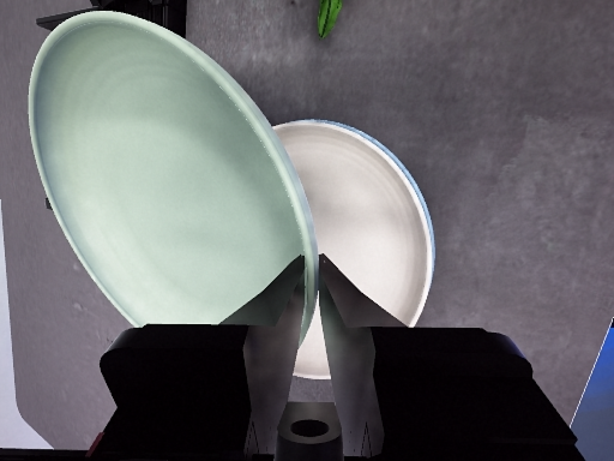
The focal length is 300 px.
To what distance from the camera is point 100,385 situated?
46.5 centimetres

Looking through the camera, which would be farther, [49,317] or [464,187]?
[49,317]

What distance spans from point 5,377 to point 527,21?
0.954 m

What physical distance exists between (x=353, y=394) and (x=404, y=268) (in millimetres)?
154

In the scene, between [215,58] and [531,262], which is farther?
[215,58]

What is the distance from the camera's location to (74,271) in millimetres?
452

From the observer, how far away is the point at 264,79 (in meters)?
0.270

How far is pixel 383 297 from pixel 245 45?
25.4cm

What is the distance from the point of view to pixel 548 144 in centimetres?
19.0

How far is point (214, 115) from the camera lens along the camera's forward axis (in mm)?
140

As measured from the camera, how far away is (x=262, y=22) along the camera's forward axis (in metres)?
0.264

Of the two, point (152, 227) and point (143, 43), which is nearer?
point (143, 43)

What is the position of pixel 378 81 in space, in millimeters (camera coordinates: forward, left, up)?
(228, -55, 115)

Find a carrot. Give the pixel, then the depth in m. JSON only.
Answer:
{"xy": [327, 18], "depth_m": 0.213}

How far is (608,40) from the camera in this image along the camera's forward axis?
172 mm

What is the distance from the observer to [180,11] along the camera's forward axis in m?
0.290

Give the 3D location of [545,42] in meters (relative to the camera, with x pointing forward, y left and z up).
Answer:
(0.184, -0.147, 0.116)

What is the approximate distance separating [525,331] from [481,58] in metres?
0.190
